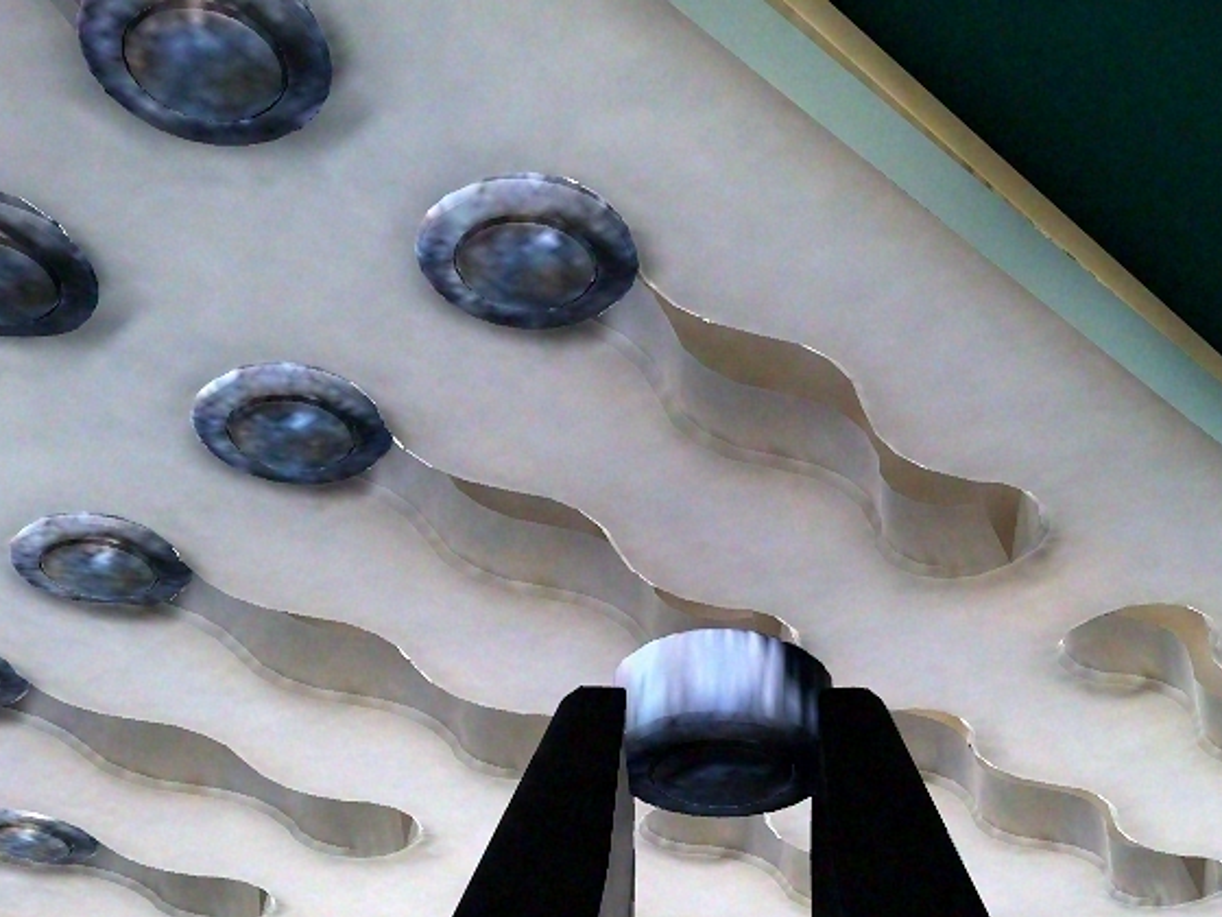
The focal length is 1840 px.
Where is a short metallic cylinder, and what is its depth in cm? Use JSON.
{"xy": [699, 693], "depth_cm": 9.5}
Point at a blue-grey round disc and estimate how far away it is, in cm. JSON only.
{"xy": [524, 256], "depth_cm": 10.0}
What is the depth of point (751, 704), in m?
0.095
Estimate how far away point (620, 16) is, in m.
0.088
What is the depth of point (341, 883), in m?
0.170
